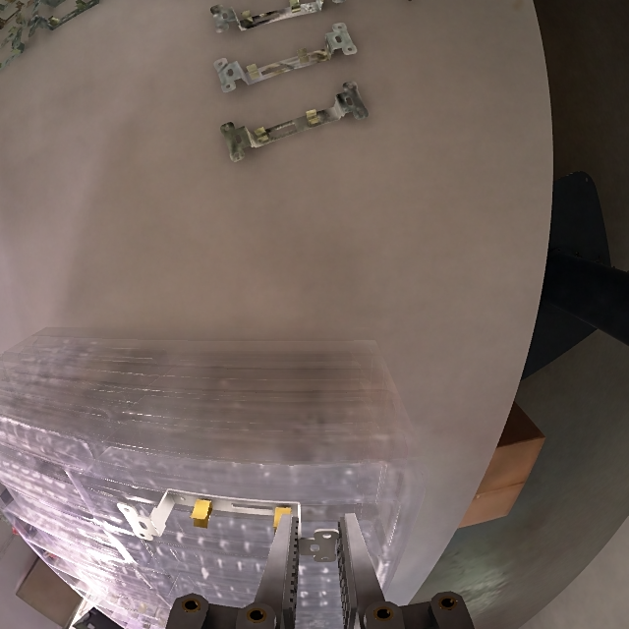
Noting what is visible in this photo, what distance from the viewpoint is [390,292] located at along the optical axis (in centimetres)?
25.7

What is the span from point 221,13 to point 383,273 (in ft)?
0.834

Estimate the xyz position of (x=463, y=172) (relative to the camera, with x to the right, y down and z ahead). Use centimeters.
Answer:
(12.2, -11.6, 22.4)

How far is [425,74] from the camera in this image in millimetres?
197

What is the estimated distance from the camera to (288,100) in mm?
207

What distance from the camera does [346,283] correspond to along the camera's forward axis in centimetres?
25.4

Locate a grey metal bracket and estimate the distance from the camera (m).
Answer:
(154,528), 0.114 m

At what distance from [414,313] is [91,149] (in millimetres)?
327

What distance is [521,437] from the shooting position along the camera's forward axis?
0.668 meters

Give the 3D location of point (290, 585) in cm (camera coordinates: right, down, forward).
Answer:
(-0.8, 9.2, 8.1)

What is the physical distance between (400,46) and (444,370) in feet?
0.956

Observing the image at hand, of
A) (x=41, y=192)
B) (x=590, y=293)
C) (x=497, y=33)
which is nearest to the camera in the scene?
(x=497, y=33)

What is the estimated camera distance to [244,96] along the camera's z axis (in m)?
0.205

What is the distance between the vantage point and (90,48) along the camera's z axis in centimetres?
17.6

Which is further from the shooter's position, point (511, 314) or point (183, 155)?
point (511, 314)

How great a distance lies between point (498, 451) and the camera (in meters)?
0.654

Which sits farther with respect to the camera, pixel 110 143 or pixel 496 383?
pixel 496 383

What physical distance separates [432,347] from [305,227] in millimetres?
153
